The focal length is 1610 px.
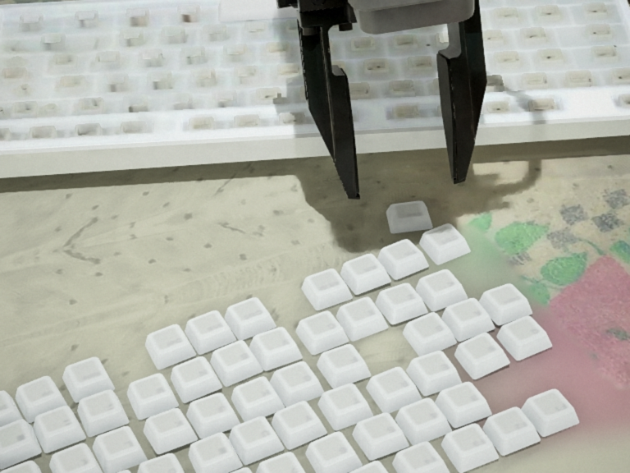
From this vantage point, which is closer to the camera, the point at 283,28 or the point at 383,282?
the point at 383,282

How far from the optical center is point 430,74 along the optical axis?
720 mm

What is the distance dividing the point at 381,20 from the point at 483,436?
0.500ft

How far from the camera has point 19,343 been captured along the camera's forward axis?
630 millimetres

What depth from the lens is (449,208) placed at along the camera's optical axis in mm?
677

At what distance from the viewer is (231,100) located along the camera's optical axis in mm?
704

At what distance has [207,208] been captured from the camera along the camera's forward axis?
2.240 feet

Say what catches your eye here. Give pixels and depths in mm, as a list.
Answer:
- white keycap (412,220): 665 mm

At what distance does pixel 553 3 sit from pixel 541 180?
0.12m

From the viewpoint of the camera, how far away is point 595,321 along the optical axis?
24.62 inches

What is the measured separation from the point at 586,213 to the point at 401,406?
0.430 ft

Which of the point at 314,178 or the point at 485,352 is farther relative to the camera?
the point at 314,178

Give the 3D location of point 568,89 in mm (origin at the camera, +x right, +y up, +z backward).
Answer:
(110, 64, -699)

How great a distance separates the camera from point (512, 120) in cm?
68.2

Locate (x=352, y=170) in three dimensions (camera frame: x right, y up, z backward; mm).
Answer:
(15, 26, -643)

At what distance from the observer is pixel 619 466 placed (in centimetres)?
57.4

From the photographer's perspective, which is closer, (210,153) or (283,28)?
(210,153)

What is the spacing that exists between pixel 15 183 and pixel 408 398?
211mm
